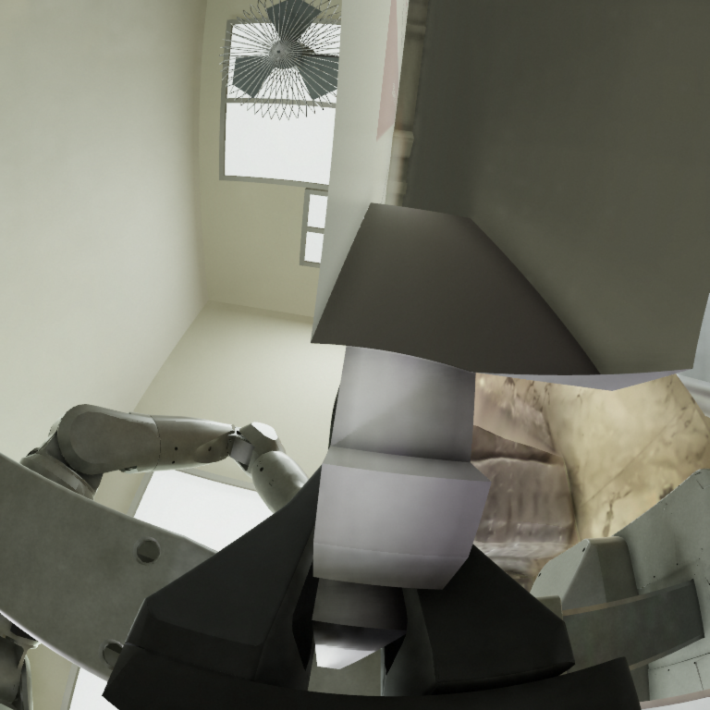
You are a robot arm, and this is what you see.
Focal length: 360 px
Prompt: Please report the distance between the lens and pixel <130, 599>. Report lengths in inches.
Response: Its depth is about 10 inches.

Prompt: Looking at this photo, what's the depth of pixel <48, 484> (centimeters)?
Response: Somewhere near 30 centimeters.

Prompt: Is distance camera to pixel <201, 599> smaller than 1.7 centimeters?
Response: no

